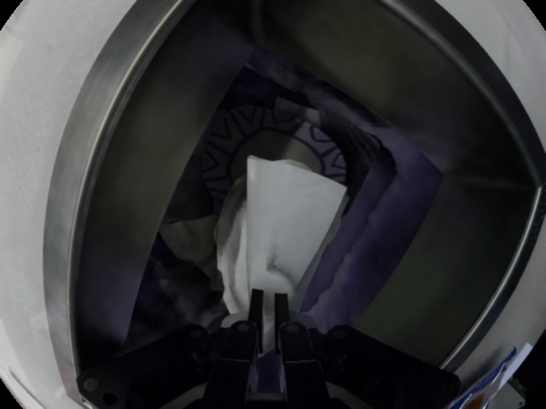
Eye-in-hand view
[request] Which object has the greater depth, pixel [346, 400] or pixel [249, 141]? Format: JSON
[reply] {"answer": "pixel [249, 141]"}
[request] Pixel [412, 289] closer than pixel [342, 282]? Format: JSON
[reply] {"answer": true}
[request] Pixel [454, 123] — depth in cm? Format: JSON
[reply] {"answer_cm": 7.1}
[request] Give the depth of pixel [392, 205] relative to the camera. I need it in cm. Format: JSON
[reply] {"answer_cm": 31.6}
